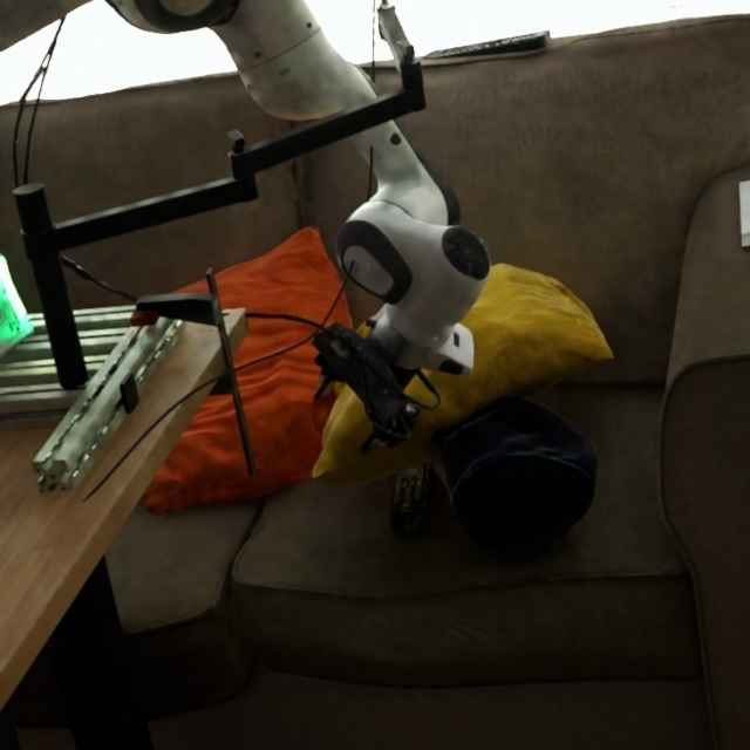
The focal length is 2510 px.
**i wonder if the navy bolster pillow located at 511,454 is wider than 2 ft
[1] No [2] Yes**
[1]

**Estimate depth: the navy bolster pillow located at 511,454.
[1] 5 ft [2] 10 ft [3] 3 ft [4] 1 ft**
[2]

